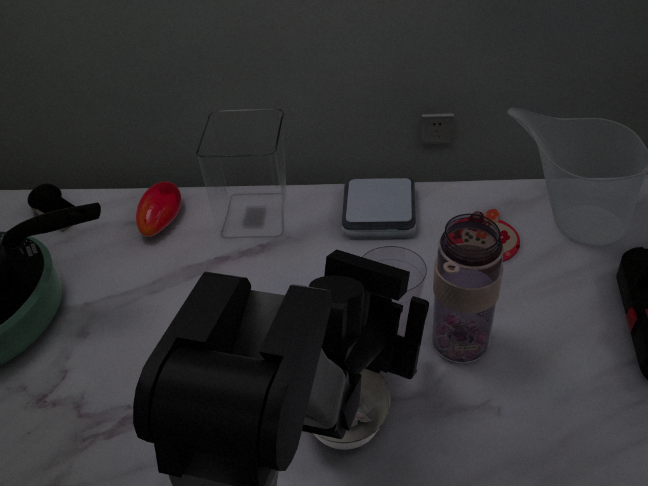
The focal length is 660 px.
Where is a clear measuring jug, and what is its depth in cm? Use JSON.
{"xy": [579, 164], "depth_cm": 107.5}
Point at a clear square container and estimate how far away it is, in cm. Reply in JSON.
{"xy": [244, 165], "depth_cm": 99.4}
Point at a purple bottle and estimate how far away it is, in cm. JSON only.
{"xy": [469, 296], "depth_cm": 78.7}
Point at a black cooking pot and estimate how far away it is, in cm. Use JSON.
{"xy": [68, 215], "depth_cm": 88.1}
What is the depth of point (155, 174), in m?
2.22
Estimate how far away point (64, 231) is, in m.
1.14
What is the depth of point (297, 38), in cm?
187.5
